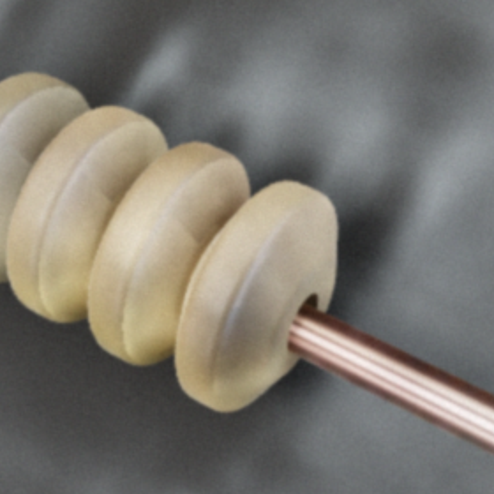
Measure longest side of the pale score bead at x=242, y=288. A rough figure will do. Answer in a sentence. I'd say 1 inch.
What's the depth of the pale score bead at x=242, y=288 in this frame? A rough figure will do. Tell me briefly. Around 5 inches.
